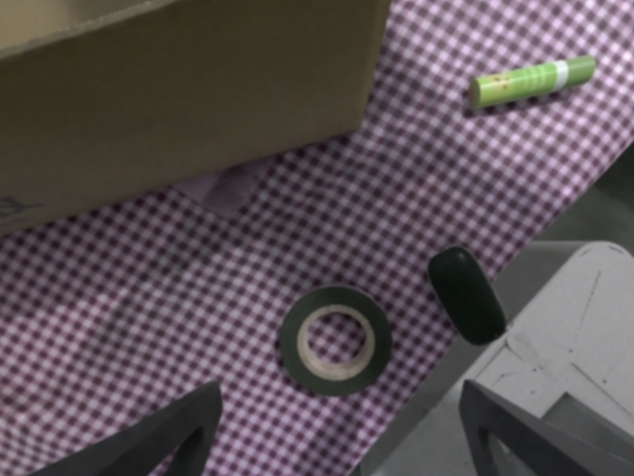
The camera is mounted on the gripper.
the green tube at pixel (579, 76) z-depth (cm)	14.9
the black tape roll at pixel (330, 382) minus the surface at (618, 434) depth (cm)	-10.5
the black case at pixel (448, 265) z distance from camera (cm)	15.1
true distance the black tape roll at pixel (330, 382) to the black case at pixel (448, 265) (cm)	9.3
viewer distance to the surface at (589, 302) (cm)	33.7
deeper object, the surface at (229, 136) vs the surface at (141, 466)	surface at (229, 136)
